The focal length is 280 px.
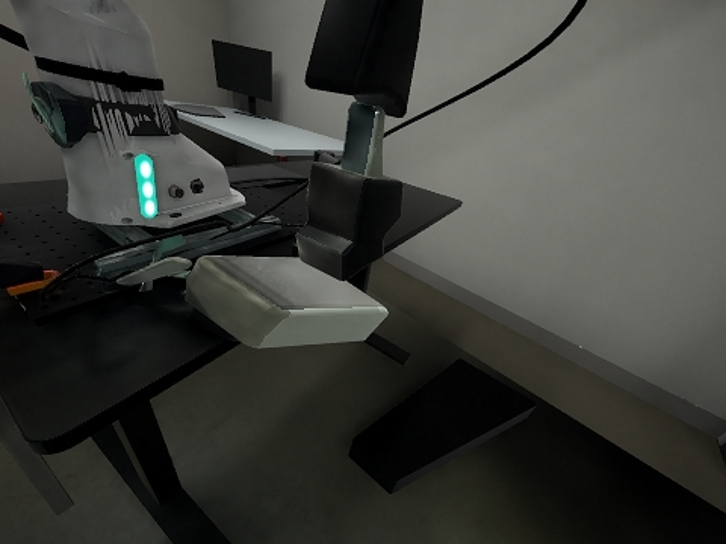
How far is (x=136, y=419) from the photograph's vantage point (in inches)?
21.11

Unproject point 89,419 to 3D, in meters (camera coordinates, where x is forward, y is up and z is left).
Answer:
(0.213, -0.109, 0.202)

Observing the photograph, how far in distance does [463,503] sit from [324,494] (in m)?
0.419

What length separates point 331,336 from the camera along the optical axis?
0.284 metres

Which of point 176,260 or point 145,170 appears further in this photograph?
point 145,170

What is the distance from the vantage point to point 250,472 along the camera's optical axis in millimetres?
838

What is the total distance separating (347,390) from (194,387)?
1.821 feet

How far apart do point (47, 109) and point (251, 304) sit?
1.057ft

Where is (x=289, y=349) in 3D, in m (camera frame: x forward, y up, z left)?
(1.251, -0.344, 0.323)

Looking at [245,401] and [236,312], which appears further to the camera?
[245,401]

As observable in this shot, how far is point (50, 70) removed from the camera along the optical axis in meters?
0.294

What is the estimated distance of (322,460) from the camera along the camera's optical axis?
2.935ft

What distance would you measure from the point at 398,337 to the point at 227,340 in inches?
47.28

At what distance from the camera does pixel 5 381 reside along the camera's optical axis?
22.6 centimetres

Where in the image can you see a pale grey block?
(214, 287)

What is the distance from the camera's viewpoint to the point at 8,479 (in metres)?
0.744

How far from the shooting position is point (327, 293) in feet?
0.810
